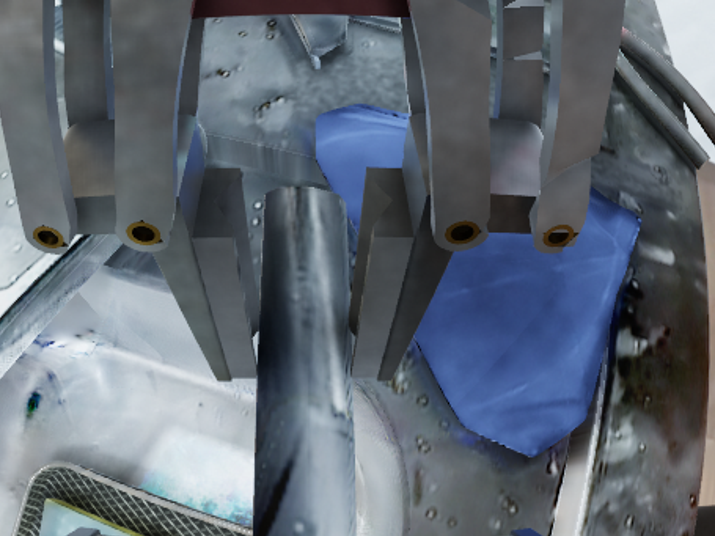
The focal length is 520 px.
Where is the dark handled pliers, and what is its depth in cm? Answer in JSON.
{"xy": [634, 43], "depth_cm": 28.6}
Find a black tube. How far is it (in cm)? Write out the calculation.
Location: (289, 425)
Edge pixels: (256, 412), (353, 412)
Span in the image = 353 - 256 = 97 px
Physical span: about 2.7 cm
Distance from the camera = focal length * physical span / span in the image = 520 * 2.7 / 97 = 14.5 cm
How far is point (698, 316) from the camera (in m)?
0.221
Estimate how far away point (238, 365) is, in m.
0.137
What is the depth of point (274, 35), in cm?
28.8
